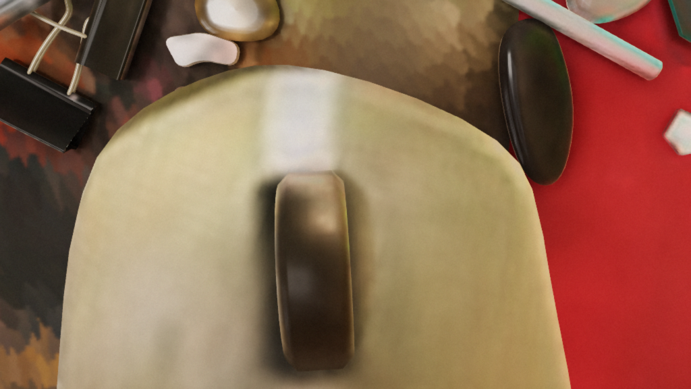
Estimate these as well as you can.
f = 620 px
* **front-most of the binder clip at column 129, row 17, the spot at pixel column 424, row 140:** the spot at pixel column 424, row 140
* **depth reading for the white slender rod at column 602, row 47:** 20.5 centimetres
* **estimated depth of the spot at pixel column 458, row 63:** 21.2 centimetres
* **estimated 3D distance, the white slender rod at column 602, row 47 to the spot at pixel column 428, row 377:** 17.6 centimetres
* **measured depth of the spot at pixel column 289, row 182:** 6.1 centimetres
* **depth margin the spot at pixel column 422, row 34 over the spot at pixel column 226, row 364:** 14.9 centimetres
* **range the spot at pixel column 226, row 364 to the binder clip at column 129, row 17:** 16.0 centimetres
* **the spot at pixel column 428, row 377 distance from lens:** 6.1 centimetres
